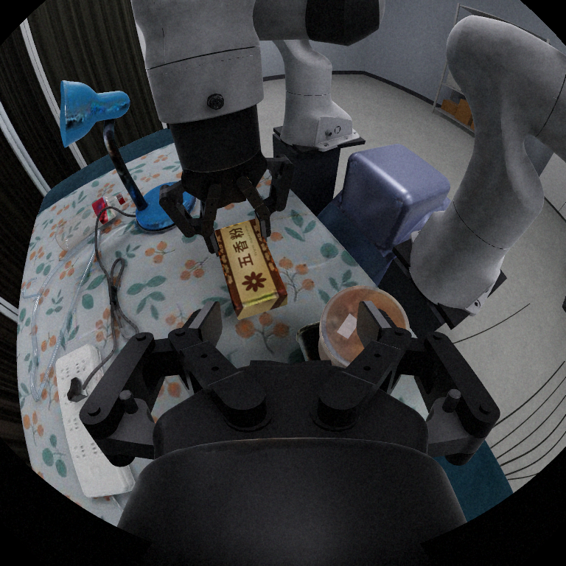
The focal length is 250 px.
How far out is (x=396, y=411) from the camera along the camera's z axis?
2.54 inches

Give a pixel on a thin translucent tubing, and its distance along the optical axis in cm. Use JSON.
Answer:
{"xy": [33, 326], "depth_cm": 33.0}

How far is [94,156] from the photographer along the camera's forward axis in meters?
1.125

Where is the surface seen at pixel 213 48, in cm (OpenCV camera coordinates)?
(-4.2, -14.3, 10.4)

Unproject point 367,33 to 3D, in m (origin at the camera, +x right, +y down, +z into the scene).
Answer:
(0.072, -0.212, 0.133)

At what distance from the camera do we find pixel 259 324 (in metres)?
0.349

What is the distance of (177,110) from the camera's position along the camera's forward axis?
13.5 centimetres

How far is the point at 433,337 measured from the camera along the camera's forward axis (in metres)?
0.100

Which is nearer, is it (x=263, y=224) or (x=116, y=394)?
(x=116, y=394)

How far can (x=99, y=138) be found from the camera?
109.6 centimetres

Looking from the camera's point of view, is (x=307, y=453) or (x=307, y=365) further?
(x=307, y=365)

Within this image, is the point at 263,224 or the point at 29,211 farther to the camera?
the point at 29,211

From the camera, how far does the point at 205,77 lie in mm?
118

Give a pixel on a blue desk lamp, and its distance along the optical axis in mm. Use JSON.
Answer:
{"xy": [80, 97], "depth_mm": 211}

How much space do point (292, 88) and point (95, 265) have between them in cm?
57.5

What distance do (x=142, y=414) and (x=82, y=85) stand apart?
1.466ft

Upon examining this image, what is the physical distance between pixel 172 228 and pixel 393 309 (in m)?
0.413

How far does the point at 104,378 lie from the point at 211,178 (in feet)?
0.629

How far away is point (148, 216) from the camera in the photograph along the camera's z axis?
0.436 m
